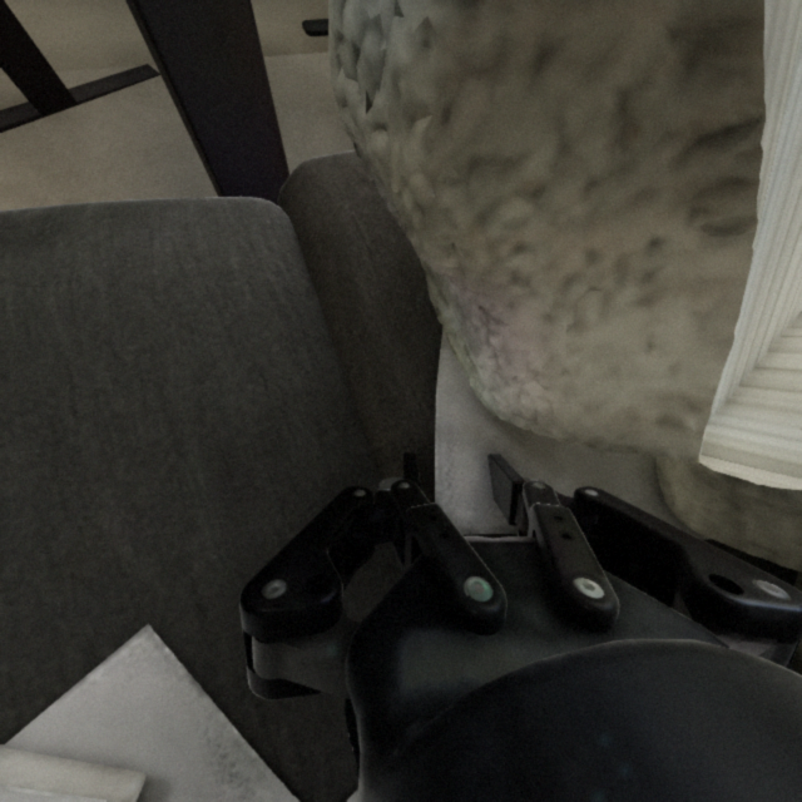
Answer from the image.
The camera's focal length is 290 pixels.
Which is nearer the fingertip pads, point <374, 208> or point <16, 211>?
Point <374, 208>.
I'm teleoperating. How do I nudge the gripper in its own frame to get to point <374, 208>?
Left by 1.9 inches, up by 6.9 inches and forward by 3.5 inches.
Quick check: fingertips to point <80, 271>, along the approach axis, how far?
1.0 inches.
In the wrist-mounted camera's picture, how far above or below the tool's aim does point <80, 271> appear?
Up by 4.5 inches.
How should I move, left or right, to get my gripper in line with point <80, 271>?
Left.
